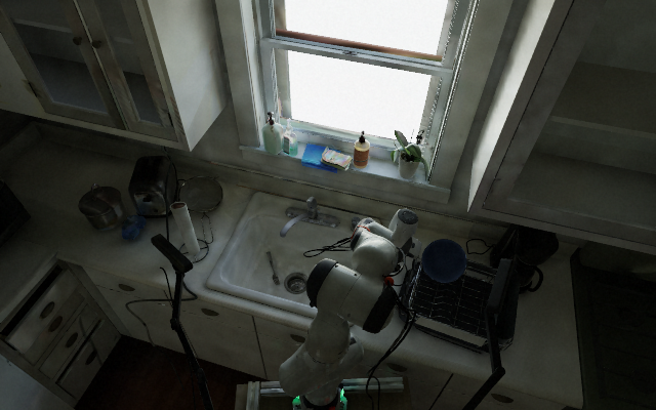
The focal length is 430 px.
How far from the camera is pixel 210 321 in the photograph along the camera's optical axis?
1.914 meters

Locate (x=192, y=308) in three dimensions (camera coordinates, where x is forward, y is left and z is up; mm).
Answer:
(1864, 586, -445)

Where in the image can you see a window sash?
(269, 71)

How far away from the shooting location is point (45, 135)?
2324mm

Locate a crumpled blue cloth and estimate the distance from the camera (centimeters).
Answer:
[129,227], 186.5 centimeters

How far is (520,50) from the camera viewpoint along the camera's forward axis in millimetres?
1164

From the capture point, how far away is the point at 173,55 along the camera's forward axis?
53.41 inches

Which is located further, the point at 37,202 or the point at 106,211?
the point at 37,202

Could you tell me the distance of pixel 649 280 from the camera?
1709mm

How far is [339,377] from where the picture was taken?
48.53 inches

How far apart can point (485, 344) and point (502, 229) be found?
0.541m

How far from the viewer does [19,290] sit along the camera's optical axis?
1.718m

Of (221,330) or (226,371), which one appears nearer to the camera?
(221,330)

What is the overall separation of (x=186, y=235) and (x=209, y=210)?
0.241 m

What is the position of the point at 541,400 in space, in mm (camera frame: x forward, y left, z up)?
(1555, -769, -703)

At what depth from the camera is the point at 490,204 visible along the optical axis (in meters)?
1.366

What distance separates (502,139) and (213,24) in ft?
3.501

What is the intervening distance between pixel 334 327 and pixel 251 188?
1250 millimetres

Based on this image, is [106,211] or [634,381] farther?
[106,211]

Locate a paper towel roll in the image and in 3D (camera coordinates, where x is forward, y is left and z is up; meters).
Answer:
[178,208], at (1.644, 0.568, -0.014)
